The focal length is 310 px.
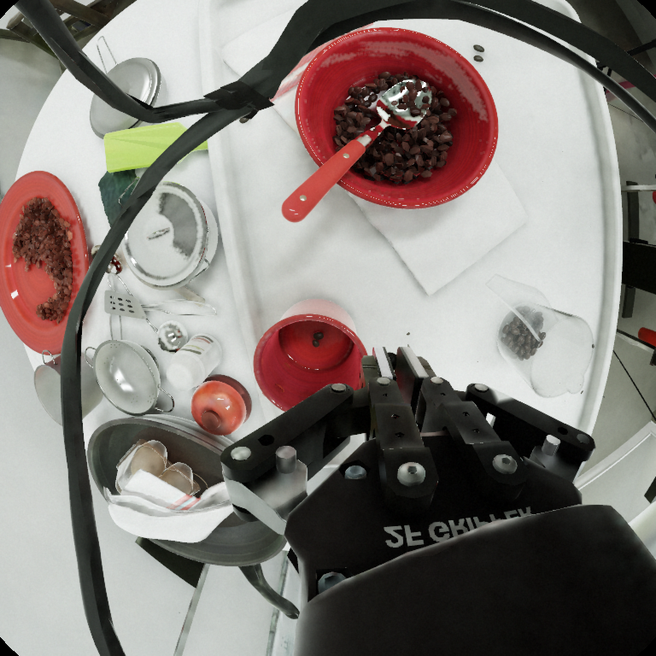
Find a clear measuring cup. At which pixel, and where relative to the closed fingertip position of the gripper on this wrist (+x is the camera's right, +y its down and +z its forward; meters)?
[531,306], offset (0.139, -0.039, 0.058)

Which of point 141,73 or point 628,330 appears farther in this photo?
point 628,330

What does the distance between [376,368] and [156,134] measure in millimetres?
289

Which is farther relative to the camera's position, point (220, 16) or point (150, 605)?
point (150, 605)

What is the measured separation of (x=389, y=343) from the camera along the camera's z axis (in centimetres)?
31.4

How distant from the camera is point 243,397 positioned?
334 mm

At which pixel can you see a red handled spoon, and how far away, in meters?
(391,117), 0.227 meters

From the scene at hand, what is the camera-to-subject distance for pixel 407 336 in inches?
12.25

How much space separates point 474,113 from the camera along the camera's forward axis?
201 millimetres

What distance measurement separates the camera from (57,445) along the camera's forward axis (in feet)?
1.421

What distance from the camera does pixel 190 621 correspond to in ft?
1.489

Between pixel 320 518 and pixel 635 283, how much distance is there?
1.834ft

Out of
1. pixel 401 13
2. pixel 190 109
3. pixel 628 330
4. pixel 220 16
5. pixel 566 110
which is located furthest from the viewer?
pixel 628 330

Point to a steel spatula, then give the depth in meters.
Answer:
(139, 309), 0.305 meters

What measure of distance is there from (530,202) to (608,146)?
14.5 cm

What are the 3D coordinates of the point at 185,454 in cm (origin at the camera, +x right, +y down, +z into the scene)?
(-19.7, 17.6, 37.5)

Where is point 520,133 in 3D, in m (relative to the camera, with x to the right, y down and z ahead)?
(0.202, -0.204, 0.237)

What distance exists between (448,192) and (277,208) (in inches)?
6.09

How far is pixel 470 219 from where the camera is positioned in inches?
10.52

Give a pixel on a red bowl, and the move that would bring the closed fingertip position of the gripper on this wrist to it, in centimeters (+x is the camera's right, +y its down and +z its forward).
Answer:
(471, 153), offset (8.8, -16.8, 4.9)

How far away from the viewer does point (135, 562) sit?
44.9cm
